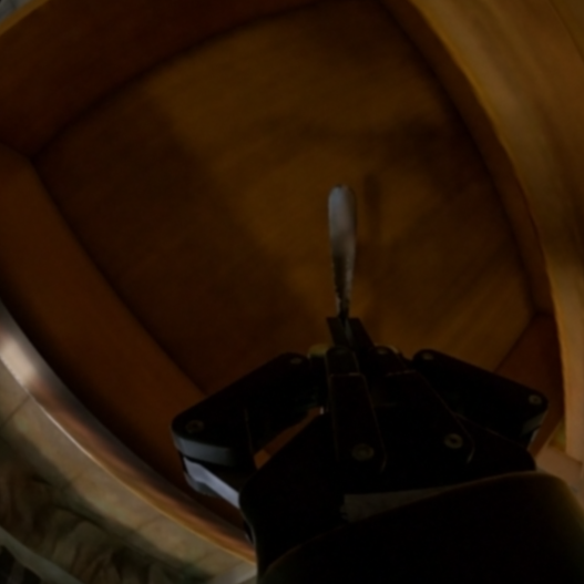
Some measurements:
nearer of the spot at pixel (397, 388) and the spot at pixel (473, 177): the spot at pixel (397, 388)
depth at the spot at pixel (453, 258): 30.0 cm
est. distance the spot at pixel (397, 388) to the spot at pixel (42, 190): 26.1 cm
the spot at pixel (12, 194) camera distance: 12.5 cm
the spot at pixel (349, 178) depth: 25.5 cm
distance camera to the spot at pixel (444, 564): 2.4 cm
